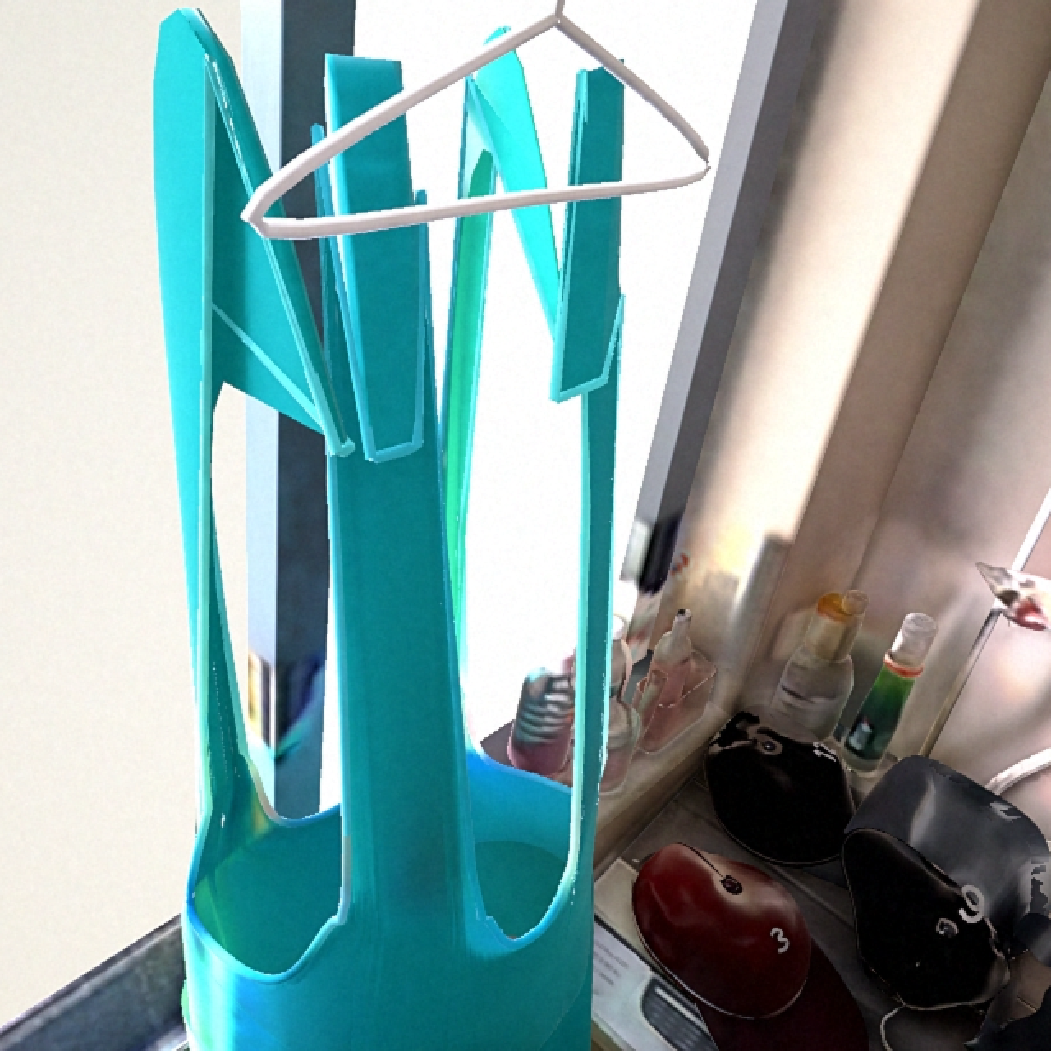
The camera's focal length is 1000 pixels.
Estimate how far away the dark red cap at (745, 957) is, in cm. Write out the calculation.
Actual size ≈ 12.7 cm
Edges: (688, 993), (806, 921)
Size in pixels = √((806 − 688)² + (993 − 921)²) = 138 px
Depth = focal length × actual size / size in pixels = 1000 × 12.7 / 138 = 92.0 cm
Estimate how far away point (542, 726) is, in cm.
93.8
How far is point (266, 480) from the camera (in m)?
0.61
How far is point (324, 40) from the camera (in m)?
0.49
